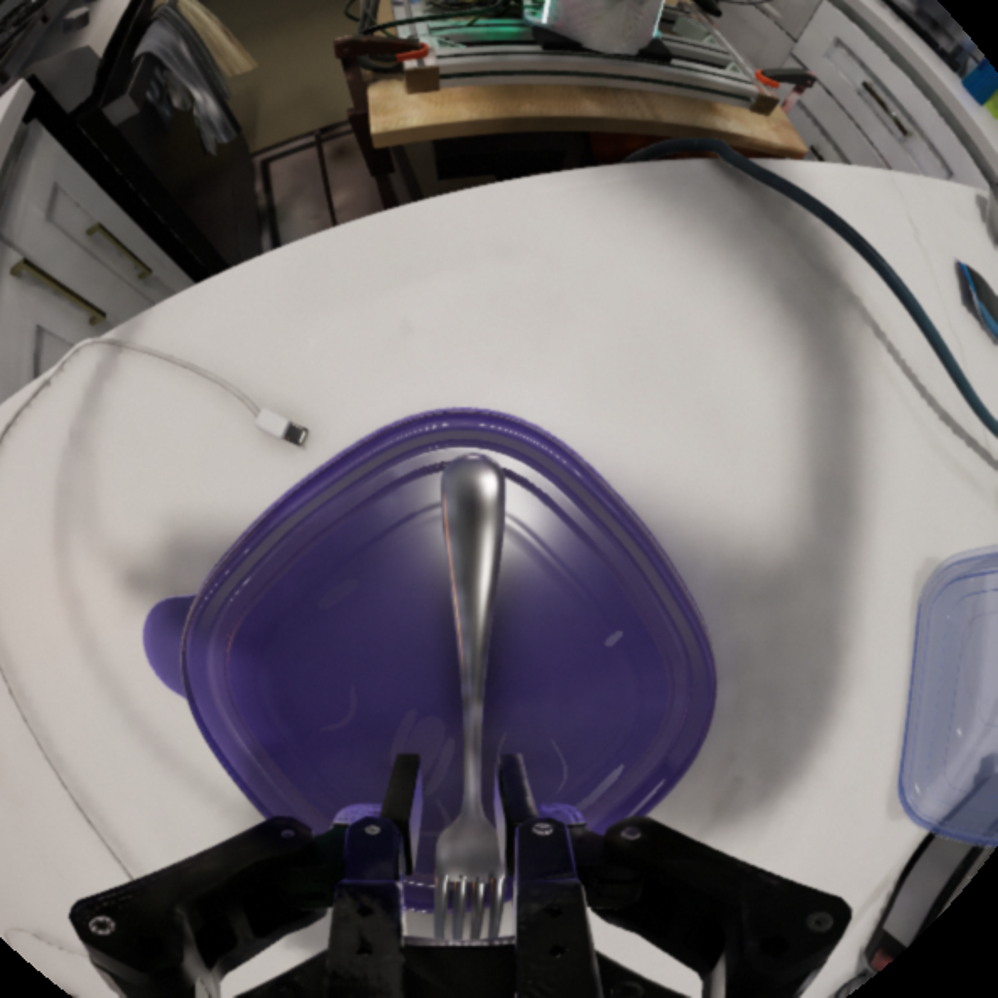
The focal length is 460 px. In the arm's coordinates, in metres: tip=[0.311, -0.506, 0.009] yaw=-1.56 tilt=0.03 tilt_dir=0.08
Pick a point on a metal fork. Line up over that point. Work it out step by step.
Metal fork: at (463, 859)
Spot straight below the gripper: (457, 761)
Error right in the image ~ 0.002 m
Error up in the image ~ -0.042 m
Image right, in the arm's axes = (cos(yaw), sin(yaw)) = (cos(-1.56), sin(-1.56)) = (0.011, -1.000)
Image up, in the arm's axes = (-sin(yaw), cos(yaw)) = (1.000, 0.011)
Move = error right * image right + error up * image up = 0.002 * (0.011, -1.000) + (-0.042) * (1.000, 0.011) = (-0.042, -0.002) m
Goal = tip + move = (0.311, -0.506) + (-0.042, -0.002) = (0.269, -0.508) m
Distance to move = sqrt((-0.042)**2 + (-0.002)**2) = 0.042 m
Lined up to begin with (within 0.02 m)? 0.042 >= 0.02, so no
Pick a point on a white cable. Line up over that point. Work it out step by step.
White cable: at (283, 424)
Spot straight below the gripper: (457, 761)
Error right in the image ~ -0.057 m
Error up in the image ~ 0.115 m
Image right, in the arm's axes = (cos(yaw), sin(yaw)) = (cos(-1.56), sin(-1.56)) = (0.011, -1.000)
Image up, in the arm's axes = (-sin(yaw), cos(yaw)) = (1.000, 0.011)
Move = error right * image right + error up * image up = -0.057 * (0.011, -1.000) + 0.115 * (1.000, 0.011) = (0.114, 0.058) m
Goal = tip + move = (0.311, -0.506) + (0.114, 0.058) = (0.425, -0.448) m
Distance to move = sqrt(0.114**2 + 0.058**2) = 0.128 m
Lined up to begin with (within 0.02 m)? 0.128 >= 0.02, so no
